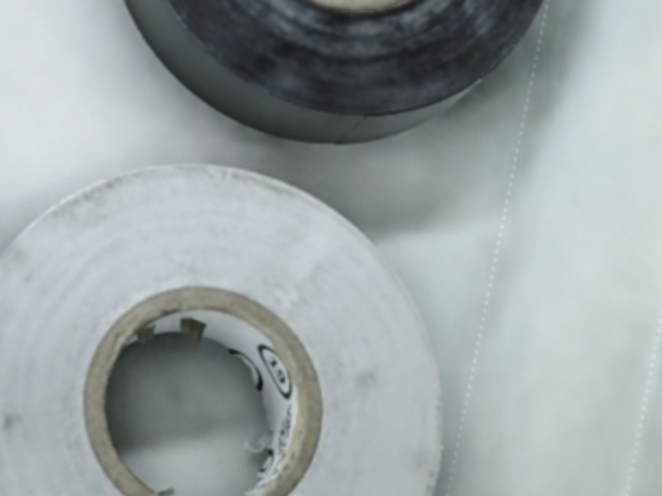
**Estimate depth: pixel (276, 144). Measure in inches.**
21.2 inches.

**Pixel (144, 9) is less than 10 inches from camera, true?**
No.

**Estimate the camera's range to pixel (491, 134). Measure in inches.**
21.6 inches.

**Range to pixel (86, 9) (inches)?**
21.1 inches.

